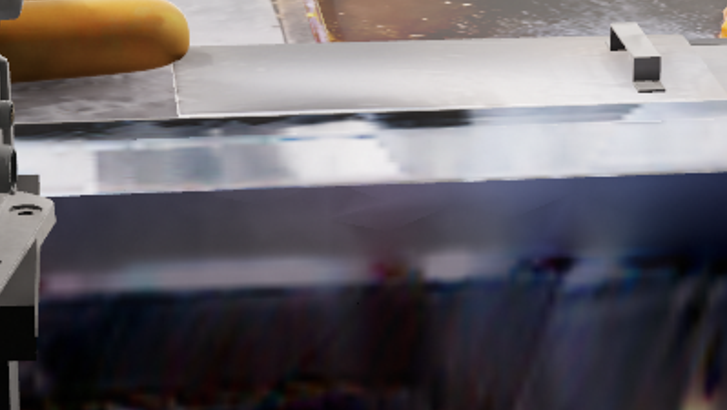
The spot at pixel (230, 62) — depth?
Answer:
approx. 1.78 metres
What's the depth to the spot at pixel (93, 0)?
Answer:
approx. 1.76 metres
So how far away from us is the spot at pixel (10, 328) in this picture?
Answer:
approx. 1.39 metres
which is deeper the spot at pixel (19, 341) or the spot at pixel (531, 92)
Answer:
the spot at pixel (531, 92)
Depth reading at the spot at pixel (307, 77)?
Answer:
approx. 1.74 metres
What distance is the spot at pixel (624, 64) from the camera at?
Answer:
approx. 1.77 metres
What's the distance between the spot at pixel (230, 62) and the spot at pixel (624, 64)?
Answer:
approx. 0.23 metres
